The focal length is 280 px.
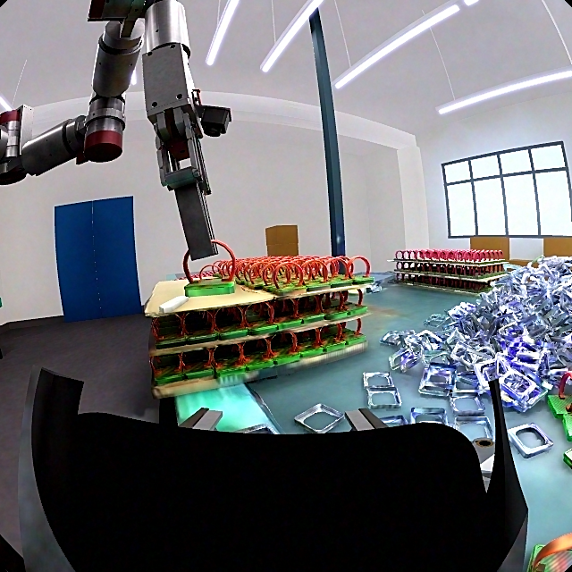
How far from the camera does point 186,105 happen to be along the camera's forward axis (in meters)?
0.190

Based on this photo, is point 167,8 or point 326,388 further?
point 326,388

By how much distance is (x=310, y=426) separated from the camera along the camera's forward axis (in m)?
0.277

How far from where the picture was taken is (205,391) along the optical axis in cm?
36.1

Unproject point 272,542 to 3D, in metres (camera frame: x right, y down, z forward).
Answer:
(-0.001, 0.026, 0.019)

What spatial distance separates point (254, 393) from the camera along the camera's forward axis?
354 mm

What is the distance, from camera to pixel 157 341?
0.350 metres

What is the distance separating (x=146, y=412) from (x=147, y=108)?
1773mm

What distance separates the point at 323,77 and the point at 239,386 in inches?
49.03

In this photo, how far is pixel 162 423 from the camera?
1147 millimetres

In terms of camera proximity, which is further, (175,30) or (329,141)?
(329,141)

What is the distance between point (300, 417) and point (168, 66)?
1.279ft

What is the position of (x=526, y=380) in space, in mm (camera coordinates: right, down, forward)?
(298, 117, 234)

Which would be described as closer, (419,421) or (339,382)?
(419,421)

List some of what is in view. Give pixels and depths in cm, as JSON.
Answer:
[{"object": "green square block", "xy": [230, 284], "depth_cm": 23.4}]

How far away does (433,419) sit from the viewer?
9.97 inches

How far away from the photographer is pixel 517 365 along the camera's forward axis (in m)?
0.261

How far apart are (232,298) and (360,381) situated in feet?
0.742
